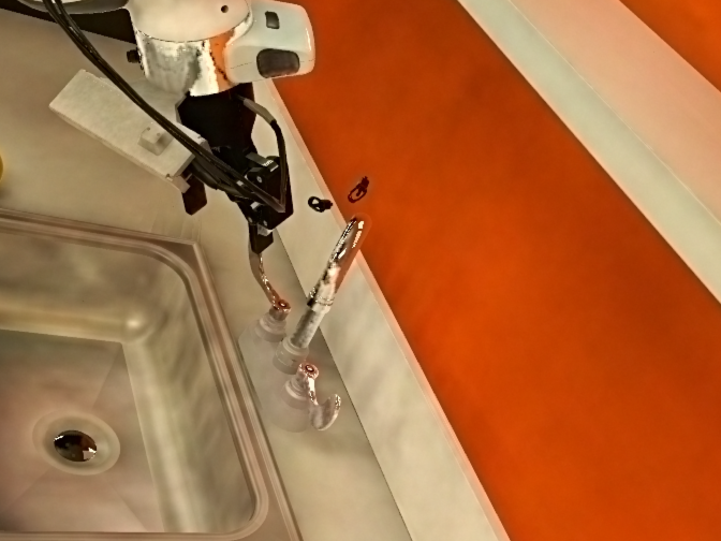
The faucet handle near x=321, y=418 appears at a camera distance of 937 millimetres.
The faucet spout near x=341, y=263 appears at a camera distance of 896 millimetres.
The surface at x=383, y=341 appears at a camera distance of 1069 millimetres.
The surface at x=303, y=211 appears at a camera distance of 1278 millimetres.
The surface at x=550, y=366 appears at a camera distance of 859 millimetres.
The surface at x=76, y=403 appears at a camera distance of 1085 millimetres.
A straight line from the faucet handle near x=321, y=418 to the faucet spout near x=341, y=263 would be 152 millimetres long.
